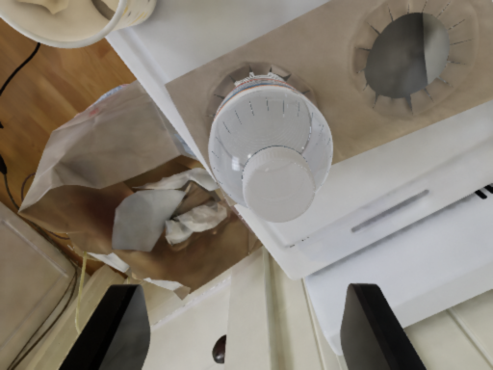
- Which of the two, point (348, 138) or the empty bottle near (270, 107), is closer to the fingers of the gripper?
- The empty bottle near (270, 107)
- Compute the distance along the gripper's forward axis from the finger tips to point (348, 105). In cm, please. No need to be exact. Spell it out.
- Sixteen centimetres
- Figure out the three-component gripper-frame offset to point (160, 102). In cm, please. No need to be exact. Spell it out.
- Eight centimetres left / two centimetres up / twenty-four centimetres forward
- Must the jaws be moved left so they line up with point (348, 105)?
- Nope
